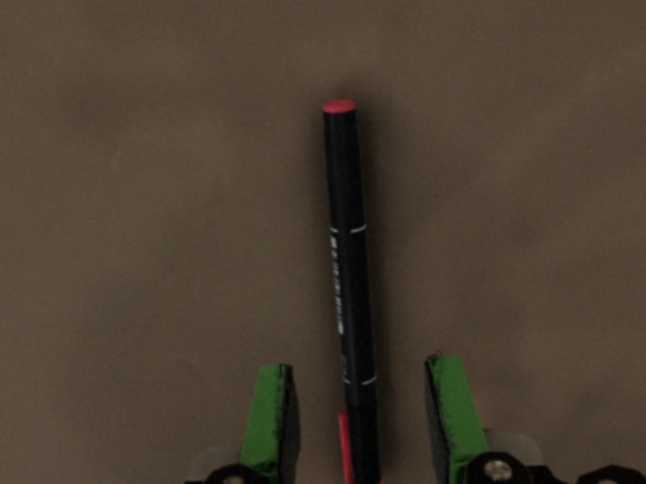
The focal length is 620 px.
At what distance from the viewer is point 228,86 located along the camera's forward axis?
170 mm

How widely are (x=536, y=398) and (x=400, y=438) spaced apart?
0.05 meters

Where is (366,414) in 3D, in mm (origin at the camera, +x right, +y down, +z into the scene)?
(14, 55, 196)

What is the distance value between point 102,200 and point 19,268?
0.04 meters

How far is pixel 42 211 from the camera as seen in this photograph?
7.25 inches

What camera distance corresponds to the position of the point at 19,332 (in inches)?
7.86

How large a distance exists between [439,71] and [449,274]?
2.35 inches

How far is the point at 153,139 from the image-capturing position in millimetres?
176

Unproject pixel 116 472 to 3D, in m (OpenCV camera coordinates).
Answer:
(-0.074, 0.083, 0.221)

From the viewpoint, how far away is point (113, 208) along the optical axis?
183 millimetres

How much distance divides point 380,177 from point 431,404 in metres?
0.07

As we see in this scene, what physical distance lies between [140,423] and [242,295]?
2.46 inches

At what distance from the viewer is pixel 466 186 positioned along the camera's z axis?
17.9 centimetres

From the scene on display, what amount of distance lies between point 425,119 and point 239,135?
0.169 feet

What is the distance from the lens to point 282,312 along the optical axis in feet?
0.64

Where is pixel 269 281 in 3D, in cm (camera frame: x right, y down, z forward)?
(-1.6, 1.2, 19.1)

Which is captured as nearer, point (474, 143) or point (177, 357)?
point (474, 143)

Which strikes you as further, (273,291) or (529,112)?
(273,291)

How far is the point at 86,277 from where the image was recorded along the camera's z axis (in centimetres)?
19.2

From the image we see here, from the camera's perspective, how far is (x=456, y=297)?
0.630ft

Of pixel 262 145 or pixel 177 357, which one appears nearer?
pixel 262 145
